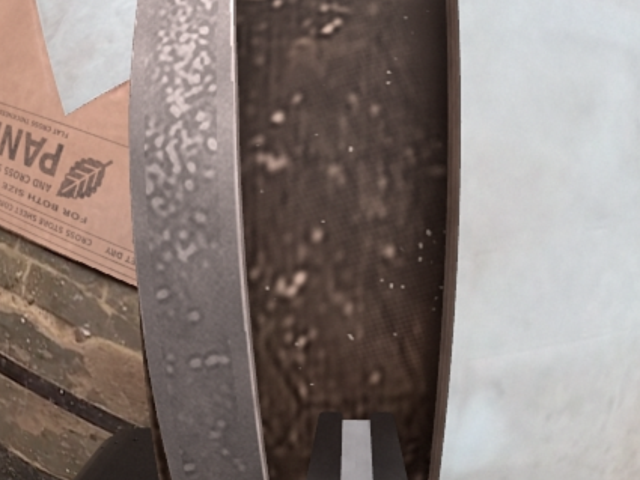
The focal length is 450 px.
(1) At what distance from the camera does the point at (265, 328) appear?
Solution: around 11.1 cm
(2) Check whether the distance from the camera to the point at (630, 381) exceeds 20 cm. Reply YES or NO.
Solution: NO
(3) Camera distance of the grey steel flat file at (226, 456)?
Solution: around 10.9 cm
